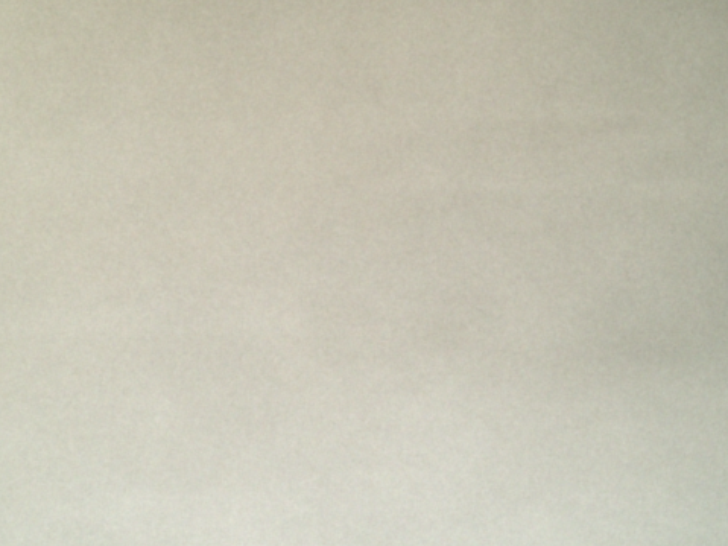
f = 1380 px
sensor-to-point (260, 513) distance = 9.7 centimetres
point (721, 221) z distance from camera = 10.4 centimetres
point (201, 171) to point (626, 485) dist = 3.8 centimetres
point (458, 417) z distance from camera = 9.9 centimetres
d(point (458, 417), point (260, 513)) = 1.6 centimetres
point (201, 171) distance from viewpoint = 10.3 centimetres
estimated 3D distance, point (661, 218) to point (721, 221) = 0.4 centimetres
